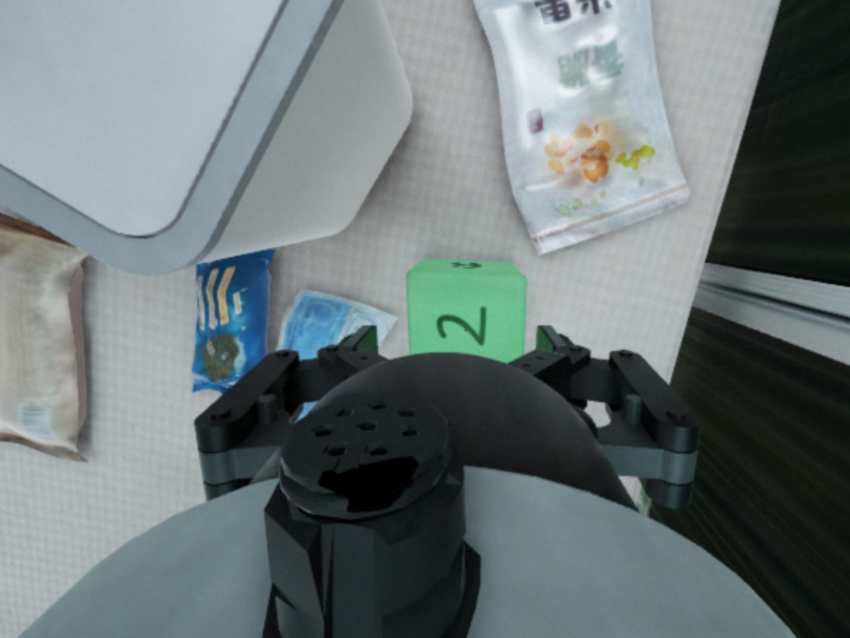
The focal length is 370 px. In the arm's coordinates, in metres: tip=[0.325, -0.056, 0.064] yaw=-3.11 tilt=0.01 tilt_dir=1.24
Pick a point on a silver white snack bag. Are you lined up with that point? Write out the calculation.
Silver white snack bag: at (574, 31)
Where the gripper would land: (458, 328)
Gap right in the picture ≈ 0.074 m
Gap up in the picture ≈ 0.181 m
Picture right, in the arm's axes = (cos(yaw), sin(yaw)) = (cos(-3.11), sin(-3.11)) = (-1.000, -0.032)
Picture up, in the arm's axes = (-sin(yaw), cos(yaw)) = (0.032, -1.000)
Move = gap right · picture right + gap up · picture up = 0.074 · (-1.000, -0.032) + 0.181 · (0.032, -1.000) = (-0.068, -0.183) m
New position = tip + move = (0.325, -0.056) + (-0.068, -0.183) = (0.257, -0.239) m
Length of the move = √((-0.068)² + (-0.183)²) = 0.195 m
Lined up (within 0.02 m)? 0.195 ≥ 0.02, so no
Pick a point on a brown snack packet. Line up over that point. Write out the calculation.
Brown snack packet: at (26, 324)
Where the gripper would land: (458, 328)
Gap right in the picture ≈ -0.316 m
Gap up in the picture ≈ -0.008 m
Picture right, in the arm's axes = (cos(yaw), sin(yaw)) = (cos(-3.11), sin(-3.11)) = (-1.000, -0.032)
Picture up, in the arm's axes = (-sin(yaw), cos(yaw)) = (0.032, -1.000)
Move = gap right · picture right + gap up · picture up = -0.316 · (-1.000, -0.032) + (-0.008) · (0.032, -1.000) = (0.316, 0.018) m
New position = tip + move = (0.325, -0.056) + (0.316, 0.018) = (0.641, -0.038) m
Length of the move = √(0.316² + 0.018²) = 0.317 m
Already lined up (within 0.02 m)? 0.317 ≥ 0.02, so no
